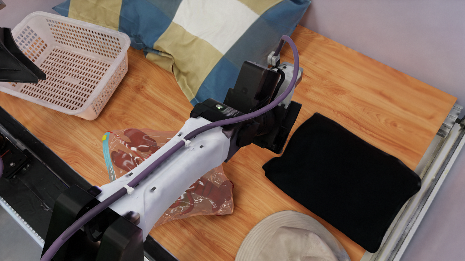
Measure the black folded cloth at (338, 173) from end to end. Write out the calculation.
Real size ≈ 28.2 cm
Endpoints: (289, 139), (396, 214)
Size in the image = sqrt((396 - 289)^2 + (214 - 139)^2) = 131 px
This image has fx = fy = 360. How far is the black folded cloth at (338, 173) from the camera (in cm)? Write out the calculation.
Depth = focal length * real size / size in the image = 360 * 28.2 / 131 = 77.5 cm
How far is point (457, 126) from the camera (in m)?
0.908
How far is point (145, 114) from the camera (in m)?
0.964
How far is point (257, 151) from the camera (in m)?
0.881
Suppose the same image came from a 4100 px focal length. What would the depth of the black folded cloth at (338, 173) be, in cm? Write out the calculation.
Depth = focal length * real size / size in the image = 4100 * 28.2 / 131 = 882.6 cm
